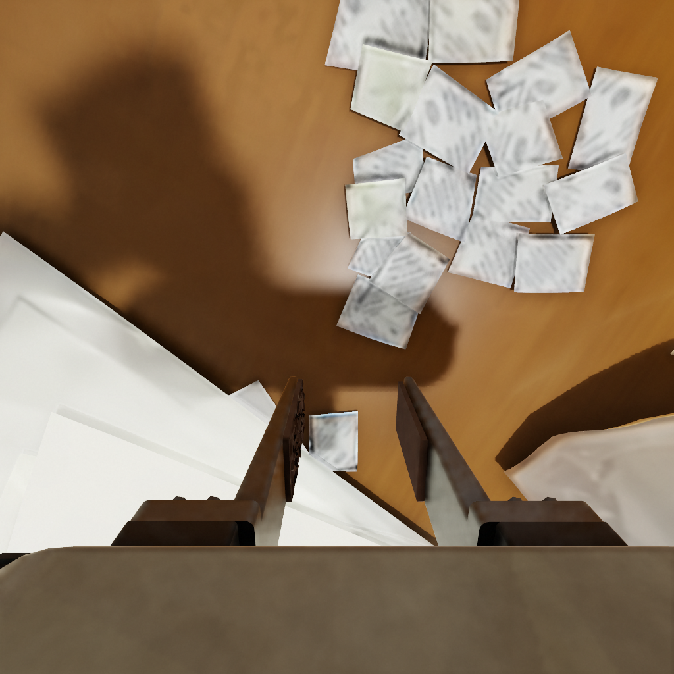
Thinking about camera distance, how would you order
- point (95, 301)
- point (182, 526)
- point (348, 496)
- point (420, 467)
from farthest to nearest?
point (348, 496), point (95, 301), point (420, 467), point (182, 526)

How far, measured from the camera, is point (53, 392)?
0.636ft

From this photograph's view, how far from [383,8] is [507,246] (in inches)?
4.68

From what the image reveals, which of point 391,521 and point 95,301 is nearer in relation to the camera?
point 95,301

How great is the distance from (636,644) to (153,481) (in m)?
0.214

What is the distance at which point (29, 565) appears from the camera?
0.061m

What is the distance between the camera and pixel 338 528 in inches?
8.38

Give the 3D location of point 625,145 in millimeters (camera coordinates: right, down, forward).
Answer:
(136, -91, 168)

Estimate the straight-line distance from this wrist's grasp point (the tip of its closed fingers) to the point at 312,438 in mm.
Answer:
59

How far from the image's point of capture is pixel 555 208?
173 millimetres

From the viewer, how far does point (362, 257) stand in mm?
181

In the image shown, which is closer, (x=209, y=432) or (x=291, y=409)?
(x=291, y=409)

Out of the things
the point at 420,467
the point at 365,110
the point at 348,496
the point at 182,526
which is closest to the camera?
the point at 182,526

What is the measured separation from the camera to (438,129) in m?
0.162

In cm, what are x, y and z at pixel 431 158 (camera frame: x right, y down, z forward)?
(4.4, -8.3, 16.6)

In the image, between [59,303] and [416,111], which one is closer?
[416,111]

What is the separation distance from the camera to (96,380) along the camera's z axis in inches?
7.61

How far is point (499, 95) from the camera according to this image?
16.2cm

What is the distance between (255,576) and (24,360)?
0.669 feet

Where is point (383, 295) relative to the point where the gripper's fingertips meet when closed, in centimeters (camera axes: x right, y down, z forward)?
(1.8, -5.2, 2.3)

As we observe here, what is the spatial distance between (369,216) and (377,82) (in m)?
0.056

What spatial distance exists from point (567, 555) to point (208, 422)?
0.178 metres

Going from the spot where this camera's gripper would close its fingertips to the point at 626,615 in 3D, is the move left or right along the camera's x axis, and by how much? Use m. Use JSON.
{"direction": "right", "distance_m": 0.037}

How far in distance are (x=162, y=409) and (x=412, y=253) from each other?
0.159 meters

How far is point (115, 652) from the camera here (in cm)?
4.8

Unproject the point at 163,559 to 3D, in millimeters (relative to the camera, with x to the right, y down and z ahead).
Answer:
(-30, 39, 62)

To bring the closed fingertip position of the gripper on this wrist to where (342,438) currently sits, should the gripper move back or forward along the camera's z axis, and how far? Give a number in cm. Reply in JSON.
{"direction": "forward", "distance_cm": 4.6}
